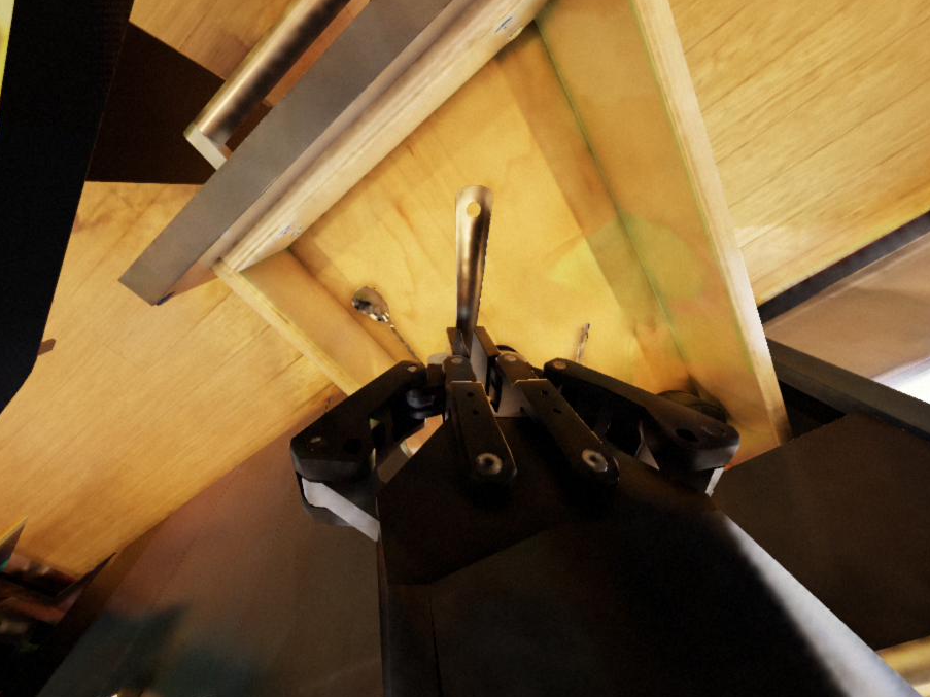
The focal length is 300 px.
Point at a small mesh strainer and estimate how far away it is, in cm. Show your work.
Location: (468, 267)
Edges: (474, 185), (474, 329)
Span in the image = 329 - 185 = 144 px
Physical span ≈ 6.8 cm
Depth = focal length * physical span / span in the image = 300 * 6.8 / 144 = 14.2 cm
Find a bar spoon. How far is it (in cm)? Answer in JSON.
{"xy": [379, 306], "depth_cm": 28.5}
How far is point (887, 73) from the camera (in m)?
0.722
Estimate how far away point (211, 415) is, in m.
1.082
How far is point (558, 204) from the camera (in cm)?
25.4
